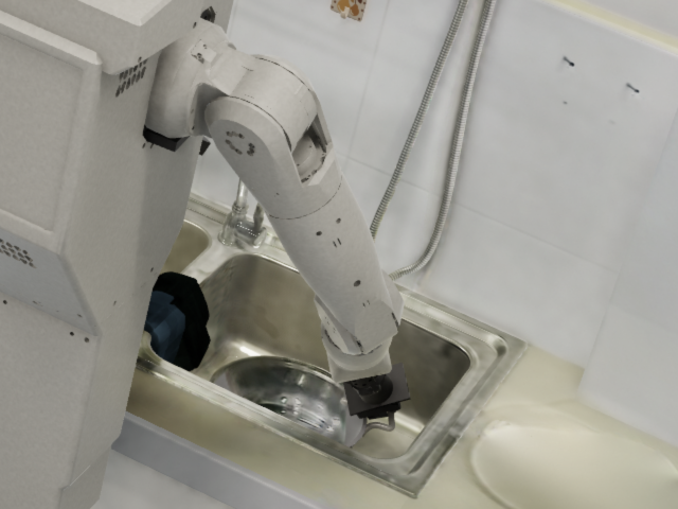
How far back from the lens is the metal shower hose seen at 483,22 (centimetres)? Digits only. 358
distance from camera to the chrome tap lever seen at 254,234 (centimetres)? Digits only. 384
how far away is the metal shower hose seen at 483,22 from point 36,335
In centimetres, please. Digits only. 95
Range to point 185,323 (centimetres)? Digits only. 369
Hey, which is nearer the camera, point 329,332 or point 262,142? point 262,142
